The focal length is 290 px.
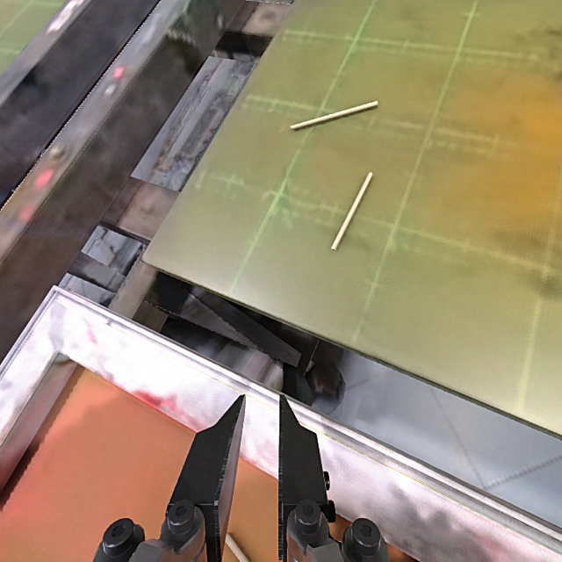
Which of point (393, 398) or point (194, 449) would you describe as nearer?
point (194, 449)

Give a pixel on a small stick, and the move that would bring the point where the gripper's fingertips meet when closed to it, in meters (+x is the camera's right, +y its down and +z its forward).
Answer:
(343, 226), offset (0.058, -0.098, 0.093)

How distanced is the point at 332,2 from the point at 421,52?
5.28 inches

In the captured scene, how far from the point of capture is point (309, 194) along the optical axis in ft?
0.826

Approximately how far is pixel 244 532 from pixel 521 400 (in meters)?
0.185

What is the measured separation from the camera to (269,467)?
16.5cm

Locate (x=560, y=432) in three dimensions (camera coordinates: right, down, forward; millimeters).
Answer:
(160, 87, 166)

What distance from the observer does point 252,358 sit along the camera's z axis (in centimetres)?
74.5

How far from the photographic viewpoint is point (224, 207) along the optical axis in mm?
261

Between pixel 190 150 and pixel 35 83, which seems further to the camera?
pixel 190 150

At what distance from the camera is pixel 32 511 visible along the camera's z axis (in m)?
0.200

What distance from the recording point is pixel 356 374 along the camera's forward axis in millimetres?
1049

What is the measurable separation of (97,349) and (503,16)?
18.67 inches

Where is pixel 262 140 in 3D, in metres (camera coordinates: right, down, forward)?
(-0.018, -0.136, 0.282)

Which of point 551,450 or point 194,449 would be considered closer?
point 194,449

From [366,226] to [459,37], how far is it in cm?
23.1

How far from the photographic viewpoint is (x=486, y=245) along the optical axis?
211 mm

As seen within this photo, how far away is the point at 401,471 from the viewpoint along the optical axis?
156 millimetres
